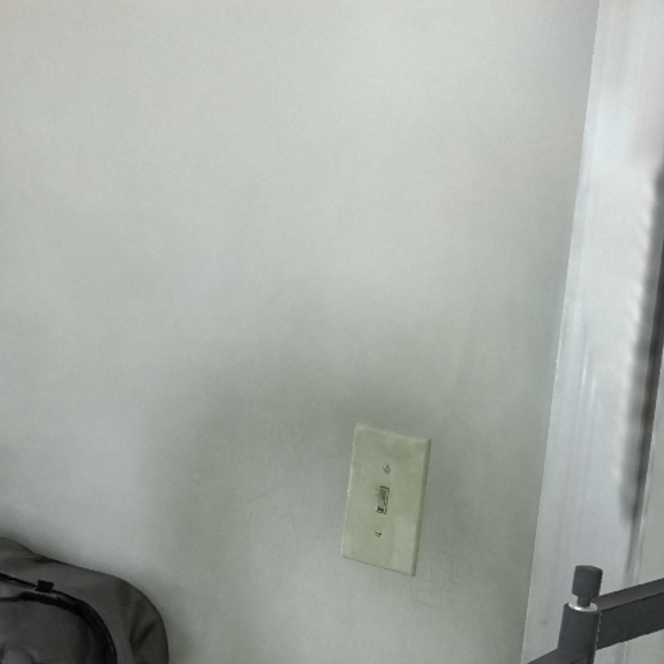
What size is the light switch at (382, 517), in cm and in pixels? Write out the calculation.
Physical size ≈ 12.5 cm
Edge pixels: (377, 566), (393, 431)
Apparent size = √((393 - 377)² + (566 - 431)²) = 136 px
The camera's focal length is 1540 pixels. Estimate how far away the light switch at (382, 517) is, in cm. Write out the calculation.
Depth = focal length · physical size / apparent size = 1540 · 12.5 / 136 = 141.5 cm
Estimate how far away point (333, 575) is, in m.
1.42
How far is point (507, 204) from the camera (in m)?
1.31
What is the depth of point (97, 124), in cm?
151.6
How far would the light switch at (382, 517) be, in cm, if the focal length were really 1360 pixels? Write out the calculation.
Depth = focal length · physical size / apparent size = 1360 · 12.5 / 136 = 125.0 cm
